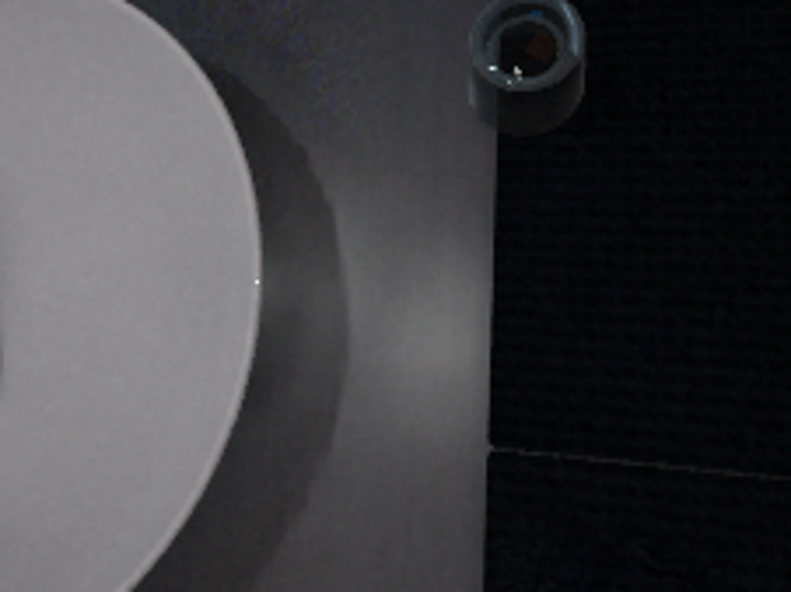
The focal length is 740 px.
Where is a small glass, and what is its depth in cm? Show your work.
Pixel: (523, 47)
Edges: (469, 63), (583, 63)
Apparent size = 583 - 469 = 114 px
Physical size ≈ 4.3 cm
Depth = focal length * physical size / apparent size = 740 * 4.3 / 114 = 27.9 cm
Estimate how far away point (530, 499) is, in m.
0.286
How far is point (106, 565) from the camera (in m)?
0.282
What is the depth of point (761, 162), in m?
0.295
